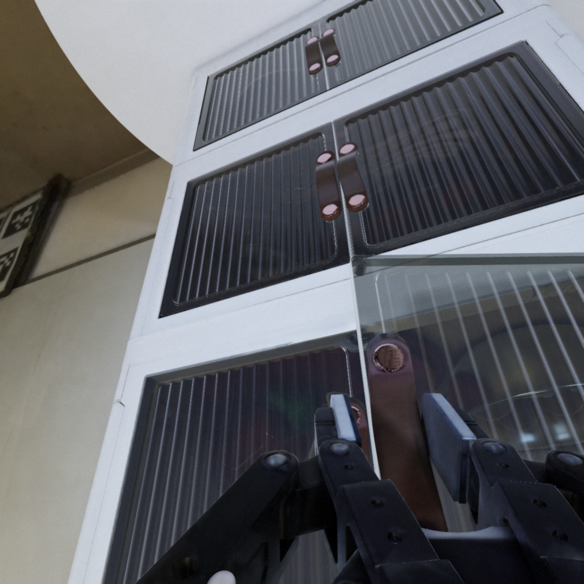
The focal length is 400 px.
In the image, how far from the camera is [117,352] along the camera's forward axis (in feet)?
3.43

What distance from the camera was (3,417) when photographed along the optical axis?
1099 millimetres

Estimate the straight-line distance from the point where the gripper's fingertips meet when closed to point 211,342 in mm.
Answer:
209

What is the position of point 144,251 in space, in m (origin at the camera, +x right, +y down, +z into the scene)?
(-0.457, -0.125, 1.242)

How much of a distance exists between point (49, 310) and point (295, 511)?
1.42m

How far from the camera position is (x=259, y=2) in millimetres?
620

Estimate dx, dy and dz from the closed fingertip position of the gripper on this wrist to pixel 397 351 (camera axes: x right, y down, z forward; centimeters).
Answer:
(1.3, -2.3, 2.5)

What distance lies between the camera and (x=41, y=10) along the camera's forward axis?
624mm

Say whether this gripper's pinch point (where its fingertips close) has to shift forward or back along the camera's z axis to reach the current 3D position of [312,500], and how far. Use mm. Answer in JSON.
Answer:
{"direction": "back", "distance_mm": 54}

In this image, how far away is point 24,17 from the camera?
4.144 feet

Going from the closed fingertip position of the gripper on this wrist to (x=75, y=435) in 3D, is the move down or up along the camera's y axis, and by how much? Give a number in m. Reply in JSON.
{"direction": "down", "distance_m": 0.290}

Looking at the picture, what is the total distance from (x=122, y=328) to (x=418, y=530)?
1.12 meters

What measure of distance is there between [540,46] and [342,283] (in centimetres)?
29.2

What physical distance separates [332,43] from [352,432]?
53.7cm

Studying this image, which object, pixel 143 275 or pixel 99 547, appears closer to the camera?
pixel 99 547

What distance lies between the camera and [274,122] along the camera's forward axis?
1.625 feet

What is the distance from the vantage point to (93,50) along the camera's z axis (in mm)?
672

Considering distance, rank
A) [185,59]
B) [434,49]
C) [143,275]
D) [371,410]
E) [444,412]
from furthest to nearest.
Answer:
[143,275] → [185,59] → [434,49] → [371,410] → [444,412]

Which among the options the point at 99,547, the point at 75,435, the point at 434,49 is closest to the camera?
the point at 99,547

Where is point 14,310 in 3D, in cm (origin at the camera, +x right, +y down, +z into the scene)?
(-95.5, 6.5, 138.0)

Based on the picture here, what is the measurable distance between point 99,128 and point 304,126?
4.696 ft

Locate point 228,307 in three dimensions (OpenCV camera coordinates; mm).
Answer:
(-56, 14, 356)

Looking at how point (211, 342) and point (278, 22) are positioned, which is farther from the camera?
point (278, 22)

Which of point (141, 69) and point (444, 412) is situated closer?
point (444, 412)

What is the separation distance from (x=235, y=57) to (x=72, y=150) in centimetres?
131.0

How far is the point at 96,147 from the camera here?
5.405 ft

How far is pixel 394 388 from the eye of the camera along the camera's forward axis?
171mm
